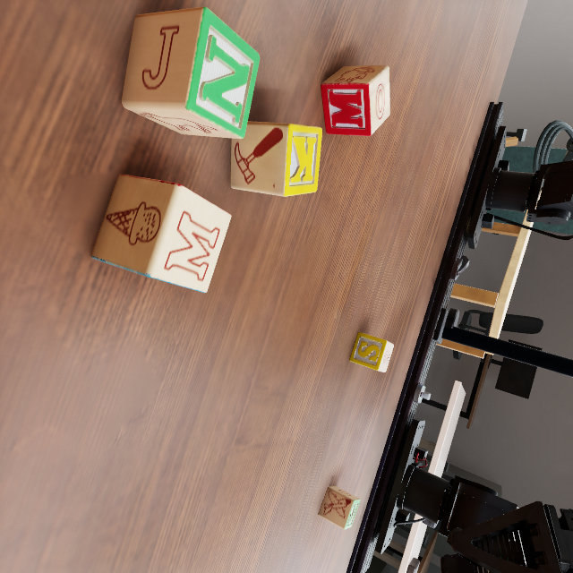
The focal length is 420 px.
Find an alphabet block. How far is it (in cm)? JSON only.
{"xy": [288, 145], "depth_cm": 17.2}
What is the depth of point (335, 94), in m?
0.237
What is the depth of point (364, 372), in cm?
45.6
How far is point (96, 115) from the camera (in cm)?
13.1
